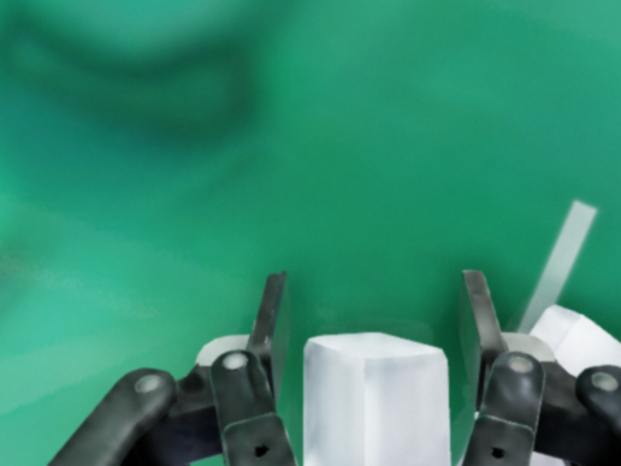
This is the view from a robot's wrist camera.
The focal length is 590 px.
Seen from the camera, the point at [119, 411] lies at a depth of 5 inches.
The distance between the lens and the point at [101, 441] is 5 inches.
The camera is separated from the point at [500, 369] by 5 inches.
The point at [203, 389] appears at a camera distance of 6 inches.
